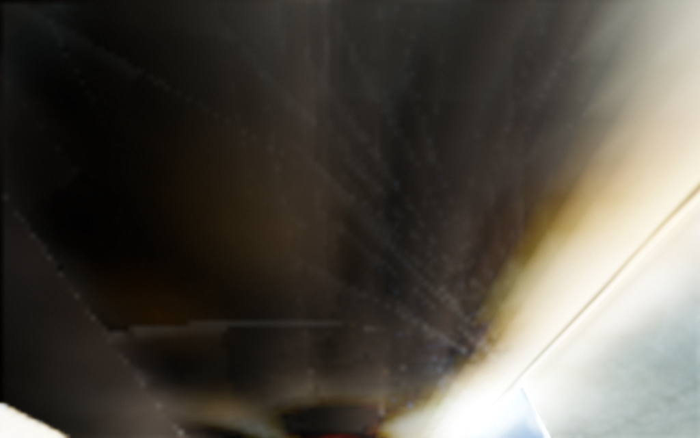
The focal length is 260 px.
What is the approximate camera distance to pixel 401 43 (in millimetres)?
138

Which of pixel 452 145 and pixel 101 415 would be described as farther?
pixel 101 415

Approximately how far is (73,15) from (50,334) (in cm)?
32.4

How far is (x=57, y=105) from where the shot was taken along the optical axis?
0.485 ft

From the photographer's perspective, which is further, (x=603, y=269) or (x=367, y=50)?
(x=603, y=269)

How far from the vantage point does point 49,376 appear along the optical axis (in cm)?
32.9

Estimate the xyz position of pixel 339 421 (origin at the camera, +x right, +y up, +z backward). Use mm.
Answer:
(-19, -366, -473)

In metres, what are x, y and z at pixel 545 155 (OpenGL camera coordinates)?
(0.135, 0.044, -0.180)

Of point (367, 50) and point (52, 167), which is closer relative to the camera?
point (367, 50)

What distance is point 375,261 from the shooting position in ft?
0.77

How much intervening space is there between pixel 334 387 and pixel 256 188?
340 mm

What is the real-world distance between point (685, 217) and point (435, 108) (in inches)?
9.64

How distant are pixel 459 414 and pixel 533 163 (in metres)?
0.50

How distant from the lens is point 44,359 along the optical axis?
30.5 centimetres

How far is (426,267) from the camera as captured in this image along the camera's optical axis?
24.1cm

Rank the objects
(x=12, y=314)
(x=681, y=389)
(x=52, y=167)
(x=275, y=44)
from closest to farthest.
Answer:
1. (x=275, y=44)
2. (x=52, y=167)
3. (x=681, y=389)
4. (x=12, y=314)

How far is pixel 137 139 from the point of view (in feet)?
0.53

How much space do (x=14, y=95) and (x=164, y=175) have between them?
78 millimetres

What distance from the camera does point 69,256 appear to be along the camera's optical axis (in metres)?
0.21

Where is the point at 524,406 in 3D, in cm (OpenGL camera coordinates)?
(27.2, -29.2, -40.7)

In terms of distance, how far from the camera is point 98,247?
8.25 inches

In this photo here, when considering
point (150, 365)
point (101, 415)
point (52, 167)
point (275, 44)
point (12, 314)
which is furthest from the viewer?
point (101, 415)

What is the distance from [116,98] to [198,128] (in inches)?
1.69
